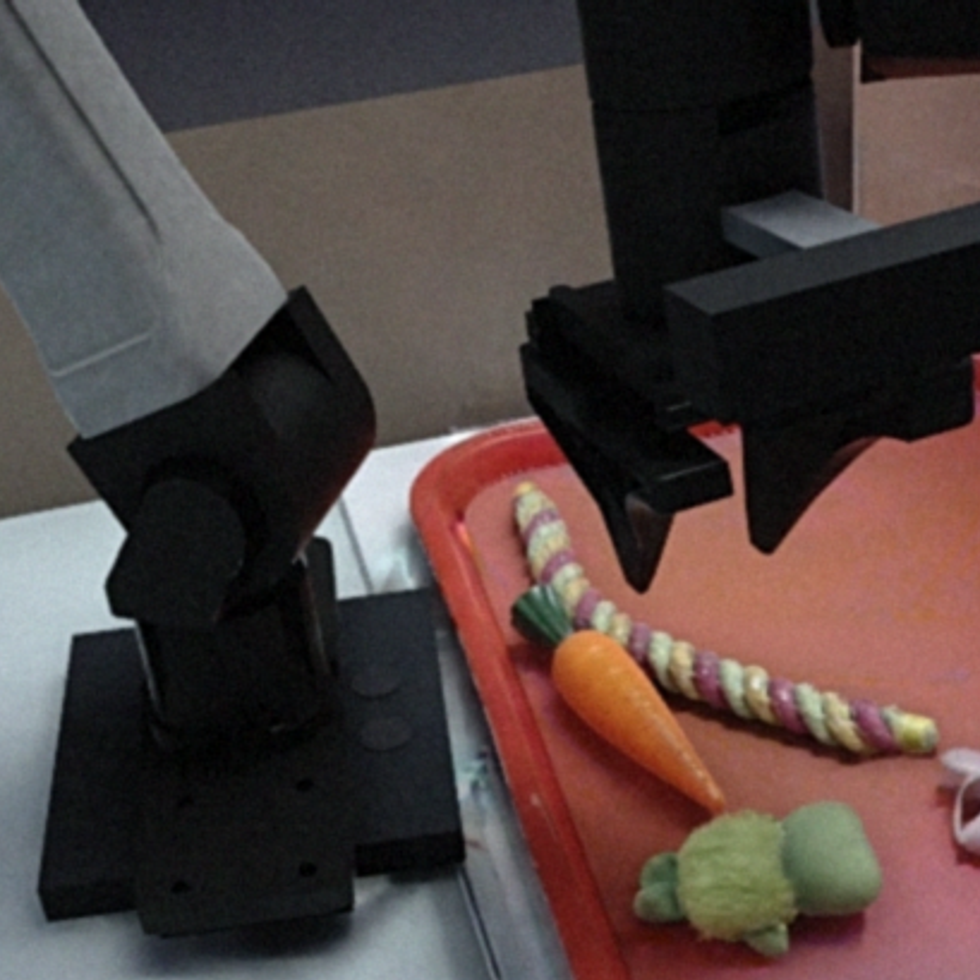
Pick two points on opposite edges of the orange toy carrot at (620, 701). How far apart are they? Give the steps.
Physical size ≈ 2.6 cm
Opposite edges: (594, 729), (646, 676)
Apparent size = √((646 - 594)² + (729 - 676)²) = 74 px
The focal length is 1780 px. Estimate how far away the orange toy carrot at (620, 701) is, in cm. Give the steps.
Depth = focal length · physical size / apparent size = 1780 · 2.6 / 74 = 62.5 cm
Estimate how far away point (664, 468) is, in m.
0.44
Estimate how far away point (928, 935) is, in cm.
54.5
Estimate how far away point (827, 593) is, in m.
0.69
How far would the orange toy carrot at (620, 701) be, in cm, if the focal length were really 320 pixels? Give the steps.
Depth = focal length · physical size / apparent size = 320 · 2.6 / 74 = 11.2 cm
